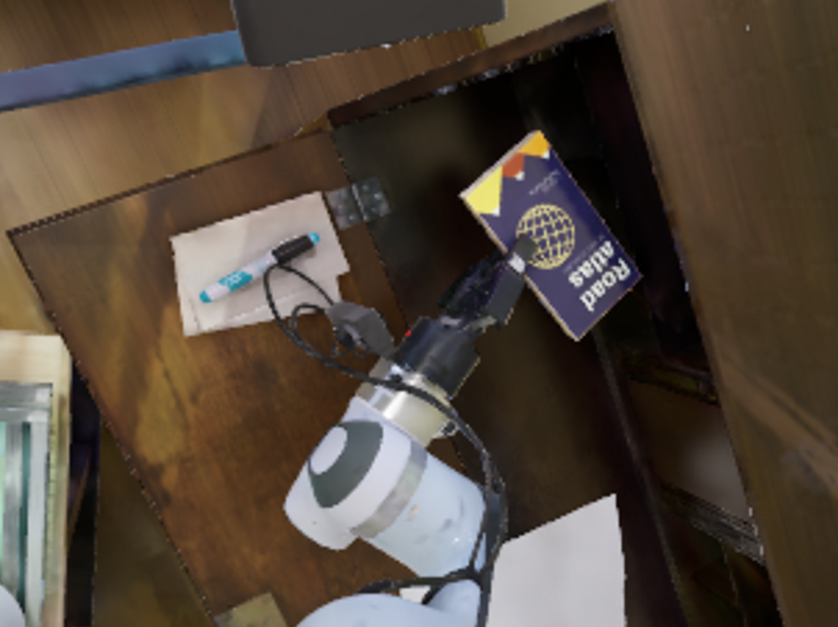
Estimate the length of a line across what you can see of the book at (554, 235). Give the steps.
True size ≈ 19.5 cm
Endpoints: (496, 161), (610, 307)
Apparent size = sqrt((610 - 496)^2 + (307 - 161)^2) = 185 px
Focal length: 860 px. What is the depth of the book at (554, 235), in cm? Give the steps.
Depth = focal length * true size / apparent size = 860 * 19.5 / 185 = 90.6 cm
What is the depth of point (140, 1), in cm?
154.2
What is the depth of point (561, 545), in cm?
113.8
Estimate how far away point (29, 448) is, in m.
0.91
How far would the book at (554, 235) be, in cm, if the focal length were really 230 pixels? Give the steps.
Depth = focal length * true size / apparent size = 230 * 19.5 / 185 = 24.2 cm
